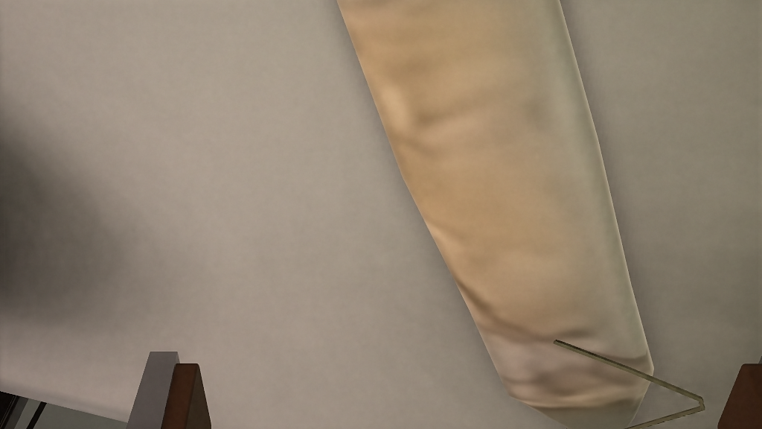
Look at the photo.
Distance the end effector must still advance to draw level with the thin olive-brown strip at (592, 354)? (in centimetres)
about 3.4 cm
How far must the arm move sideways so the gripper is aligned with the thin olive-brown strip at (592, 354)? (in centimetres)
right 2.9 cm
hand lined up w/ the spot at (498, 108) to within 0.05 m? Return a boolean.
true
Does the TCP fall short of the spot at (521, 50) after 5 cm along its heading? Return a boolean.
false
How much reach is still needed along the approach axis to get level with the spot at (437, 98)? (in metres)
about 0.037 m
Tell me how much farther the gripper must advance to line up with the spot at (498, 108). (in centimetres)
about 3.6 cm
